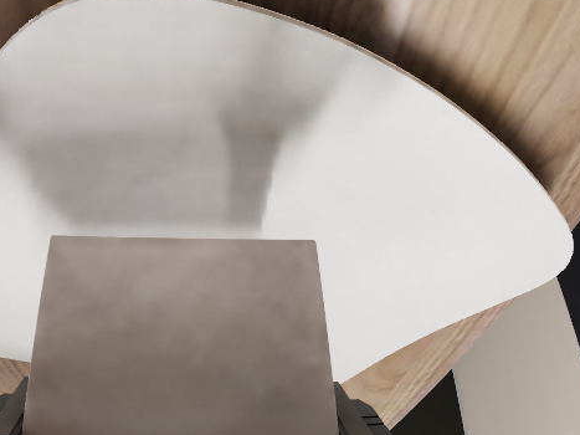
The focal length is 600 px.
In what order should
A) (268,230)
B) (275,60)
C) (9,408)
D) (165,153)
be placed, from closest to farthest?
(9,408) → (275,60) → (165,153) → (268,230)

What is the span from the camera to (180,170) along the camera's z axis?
0.589ft

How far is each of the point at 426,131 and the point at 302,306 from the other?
64 mm

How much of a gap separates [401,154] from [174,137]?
67mm

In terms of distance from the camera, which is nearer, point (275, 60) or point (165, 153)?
point (275, 60)

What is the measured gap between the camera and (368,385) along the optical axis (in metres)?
0.36

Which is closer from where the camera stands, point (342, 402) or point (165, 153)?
point (342, 402)

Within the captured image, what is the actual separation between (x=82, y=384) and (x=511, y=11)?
0.461ft

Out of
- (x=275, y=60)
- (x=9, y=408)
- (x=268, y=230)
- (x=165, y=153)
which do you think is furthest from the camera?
(x=268, y=230)

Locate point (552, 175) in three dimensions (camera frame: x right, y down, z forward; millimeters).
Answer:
(98, -15, 209)

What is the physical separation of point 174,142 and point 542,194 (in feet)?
0.38

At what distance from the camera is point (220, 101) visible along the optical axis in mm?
150

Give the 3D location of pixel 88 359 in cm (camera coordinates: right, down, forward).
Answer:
(-4.1, 3.0, 11.7)

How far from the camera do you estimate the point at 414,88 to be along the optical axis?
0.478 ft

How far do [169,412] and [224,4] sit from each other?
0.269ft

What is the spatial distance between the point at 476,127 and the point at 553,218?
5.3cm

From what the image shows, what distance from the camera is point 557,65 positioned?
166mm

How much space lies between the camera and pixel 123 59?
127 mm

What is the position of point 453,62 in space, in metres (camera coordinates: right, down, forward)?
(0.047, -0.043, 0.162)

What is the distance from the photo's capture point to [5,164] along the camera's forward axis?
159mm

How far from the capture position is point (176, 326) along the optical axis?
0.411ft

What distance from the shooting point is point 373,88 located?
147mm
